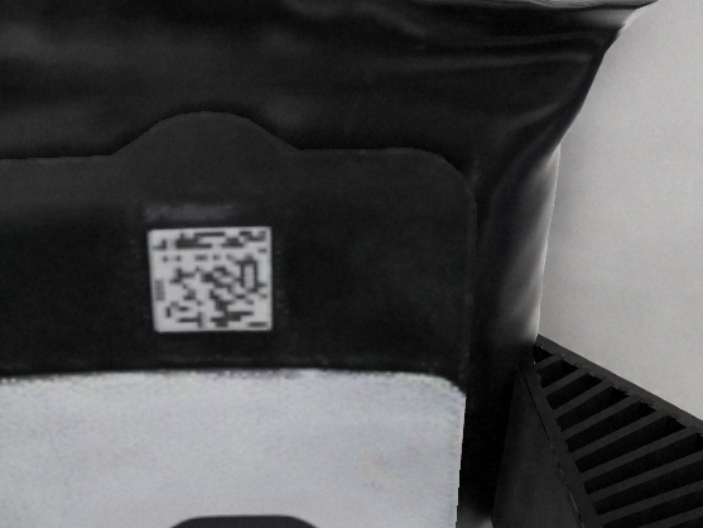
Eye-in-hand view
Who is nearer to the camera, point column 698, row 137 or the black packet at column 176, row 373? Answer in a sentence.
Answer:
Comparing point column 698, row 137 and the black packet at column 176, row 373, the smaller distance from the camera belongs to the black packet at column 176, row 373.
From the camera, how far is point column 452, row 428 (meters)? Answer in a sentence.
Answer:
Seen from the camera, point column 452, row 428 lies at a depth of 0.122 metres.
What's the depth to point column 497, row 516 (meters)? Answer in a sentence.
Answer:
The estimated depth of point column 497, row 516 from the camera is 0.143 metres.
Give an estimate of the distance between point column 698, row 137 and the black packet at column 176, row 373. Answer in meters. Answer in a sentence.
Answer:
The distance from point column 698, row 137 to the black packet at column 176, row 373 is 0.076 metres.
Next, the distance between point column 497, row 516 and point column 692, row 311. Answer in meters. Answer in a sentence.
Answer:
In the real scene, point column 497, row 516 and point column 692, row 311 are separated by 0.046 metres, point to point.
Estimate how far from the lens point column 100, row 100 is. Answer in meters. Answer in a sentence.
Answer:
The camera is separated from point column 100, row 100 by 0.108 metres.
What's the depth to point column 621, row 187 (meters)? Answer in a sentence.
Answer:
The image puts point column 621, row 187 at a depth of 0.153 metres.
